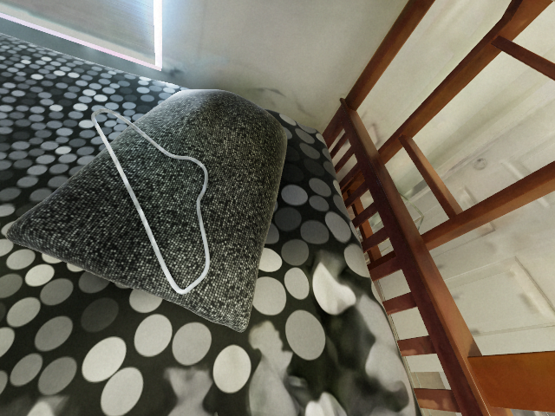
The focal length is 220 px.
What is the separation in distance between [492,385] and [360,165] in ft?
2.18

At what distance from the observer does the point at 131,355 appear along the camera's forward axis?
0.36m

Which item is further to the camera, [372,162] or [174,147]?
[372,162]

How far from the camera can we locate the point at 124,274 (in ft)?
1.20

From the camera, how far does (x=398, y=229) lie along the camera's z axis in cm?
64.1

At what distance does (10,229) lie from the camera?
1.177 feet

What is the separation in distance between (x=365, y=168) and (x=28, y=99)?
3.436 ft

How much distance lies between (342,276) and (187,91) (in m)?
0.69

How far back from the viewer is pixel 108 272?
0.37 metres

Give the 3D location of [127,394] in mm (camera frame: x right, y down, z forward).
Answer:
(-235, 291, 336)

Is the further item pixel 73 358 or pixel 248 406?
pixel 248 406

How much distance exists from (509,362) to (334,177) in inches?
24.12

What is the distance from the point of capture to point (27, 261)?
38.9 centimetres

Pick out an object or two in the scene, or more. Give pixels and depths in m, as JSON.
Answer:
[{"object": "white hanger", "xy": [161, 261], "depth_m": 0.345}]

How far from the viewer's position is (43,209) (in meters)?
0.36

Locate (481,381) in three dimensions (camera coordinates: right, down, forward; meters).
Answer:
(0.378, 0.322, 0.434)

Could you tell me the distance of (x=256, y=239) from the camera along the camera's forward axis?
463mm

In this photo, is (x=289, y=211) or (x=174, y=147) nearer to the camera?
(x=174, y=147)
